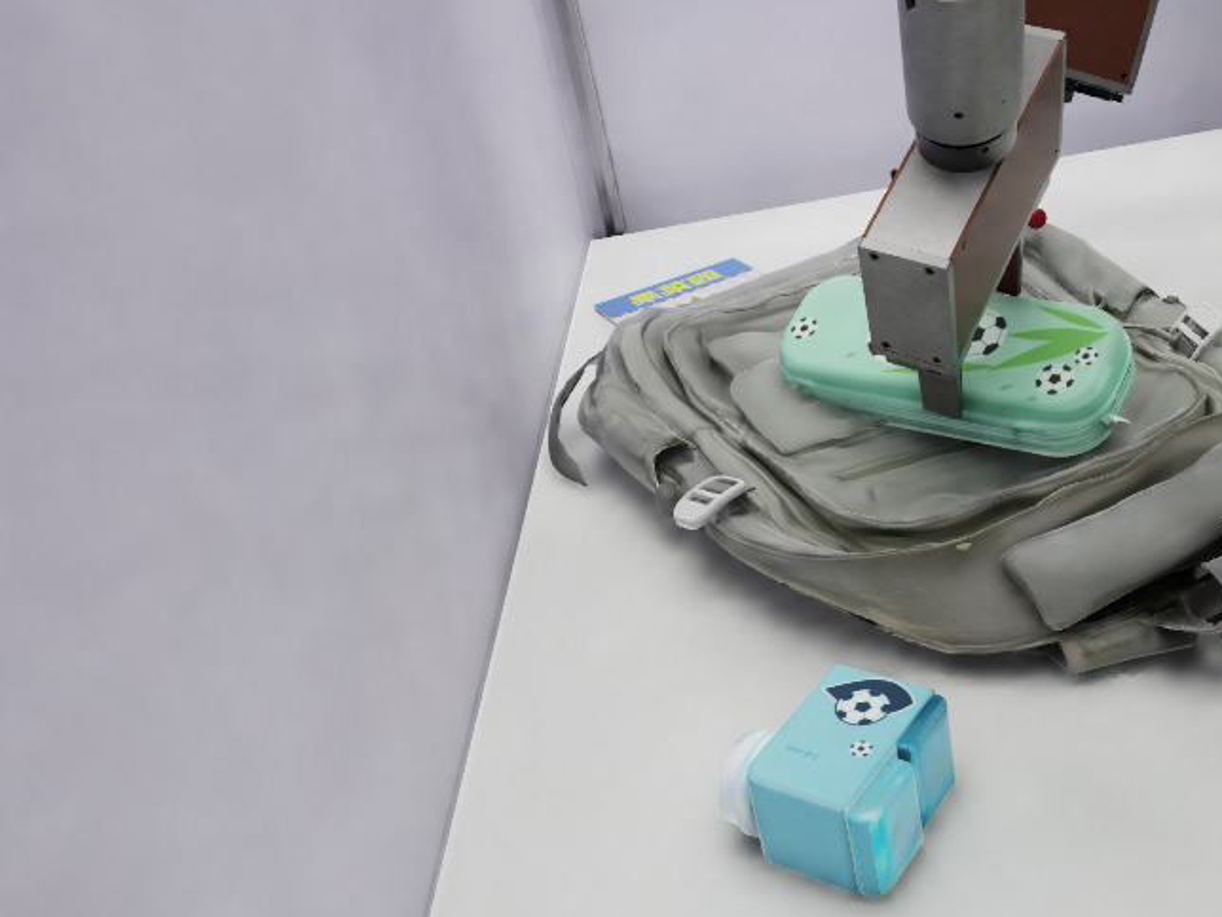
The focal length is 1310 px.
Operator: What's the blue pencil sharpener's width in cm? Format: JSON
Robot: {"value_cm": 7.7}
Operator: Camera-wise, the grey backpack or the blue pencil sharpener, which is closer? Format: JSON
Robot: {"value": "blue pencil sharpener"}
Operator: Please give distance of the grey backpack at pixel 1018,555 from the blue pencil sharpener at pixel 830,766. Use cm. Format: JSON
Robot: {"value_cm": 14.5}
